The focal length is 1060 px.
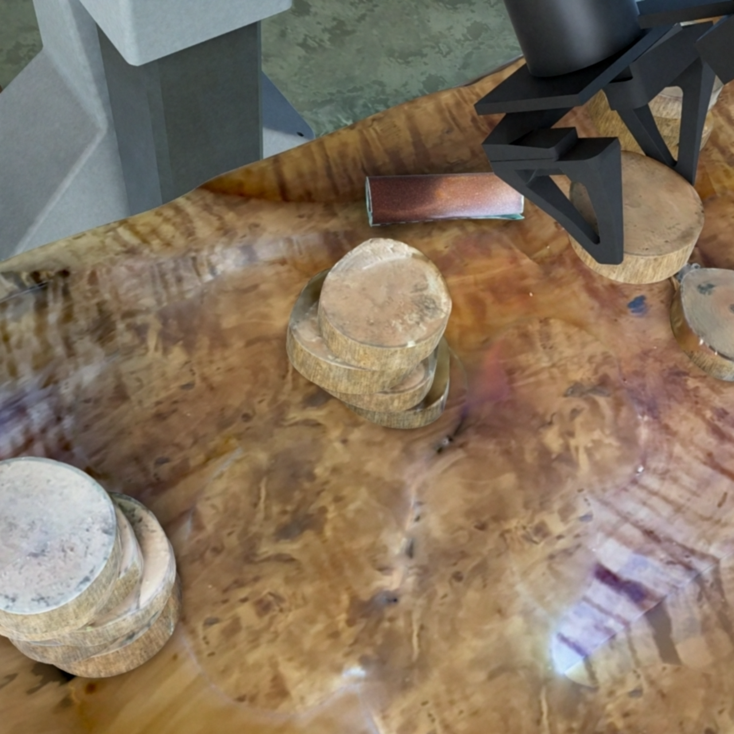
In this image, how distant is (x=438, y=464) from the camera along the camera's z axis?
1.991ft

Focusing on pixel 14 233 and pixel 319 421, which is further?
pixel 14 233

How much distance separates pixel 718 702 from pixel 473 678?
12.7cm

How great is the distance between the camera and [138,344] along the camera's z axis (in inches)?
25.04

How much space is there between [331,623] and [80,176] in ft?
2.80

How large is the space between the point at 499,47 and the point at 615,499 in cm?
162.9

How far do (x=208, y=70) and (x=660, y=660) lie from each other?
0.68m

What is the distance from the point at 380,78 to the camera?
2000 mm

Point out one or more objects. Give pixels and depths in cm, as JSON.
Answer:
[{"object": "reddish-brown cylinder", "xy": [400, 206], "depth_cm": 68.0}]

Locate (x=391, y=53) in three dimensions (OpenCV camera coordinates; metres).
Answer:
(0.047, -0.605, 2.038)

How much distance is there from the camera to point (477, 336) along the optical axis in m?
0.66

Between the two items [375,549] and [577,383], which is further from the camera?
[577,383]

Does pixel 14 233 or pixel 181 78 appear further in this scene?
pixel 14 233

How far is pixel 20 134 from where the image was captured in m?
1.30

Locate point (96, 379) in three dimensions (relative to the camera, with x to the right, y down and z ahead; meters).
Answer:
(-0.159, 0.008, 0.621)

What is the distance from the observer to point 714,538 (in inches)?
23.39

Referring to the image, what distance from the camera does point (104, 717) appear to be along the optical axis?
20.44 inches

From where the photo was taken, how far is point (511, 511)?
594 millimetres
